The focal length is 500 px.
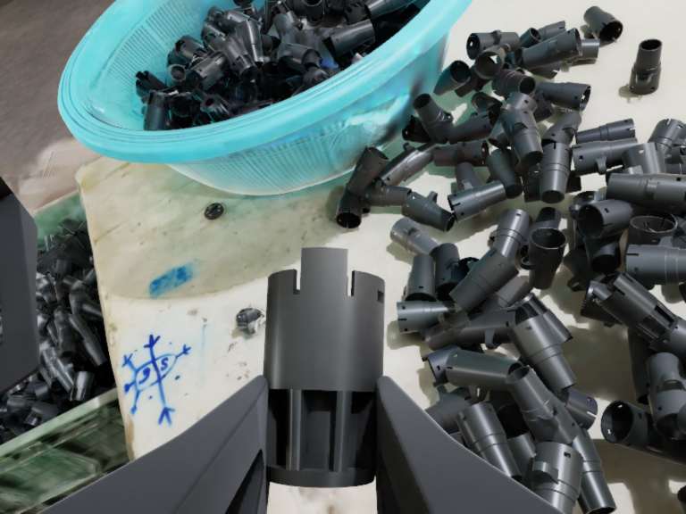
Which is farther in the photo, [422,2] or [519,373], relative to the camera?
[422,2]

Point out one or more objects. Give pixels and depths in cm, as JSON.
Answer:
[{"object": "sleeve", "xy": [569, 93], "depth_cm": 45.9}]

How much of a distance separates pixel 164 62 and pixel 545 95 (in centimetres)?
47.1

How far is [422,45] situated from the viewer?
37.5 cm

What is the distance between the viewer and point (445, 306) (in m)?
0.385

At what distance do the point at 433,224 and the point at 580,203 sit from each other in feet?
0.388

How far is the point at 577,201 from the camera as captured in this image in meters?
0.403

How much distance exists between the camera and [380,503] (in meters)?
0.087

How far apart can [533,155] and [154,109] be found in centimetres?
40.4

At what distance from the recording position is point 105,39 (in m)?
0.585

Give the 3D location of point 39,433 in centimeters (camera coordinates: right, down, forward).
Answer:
(-36.4, 21.2, 60.1)

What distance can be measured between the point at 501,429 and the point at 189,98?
0.459 m

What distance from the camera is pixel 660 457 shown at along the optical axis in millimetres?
290

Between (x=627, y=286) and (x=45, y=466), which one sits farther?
(x=45, y=466)

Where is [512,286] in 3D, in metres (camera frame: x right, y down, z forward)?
(0.123, 0.021, 0.364)

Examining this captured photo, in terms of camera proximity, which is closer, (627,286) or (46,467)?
(627,286)

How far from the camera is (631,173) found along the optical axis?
13.65 inches

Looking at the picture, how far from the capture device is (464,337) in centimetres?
35.4
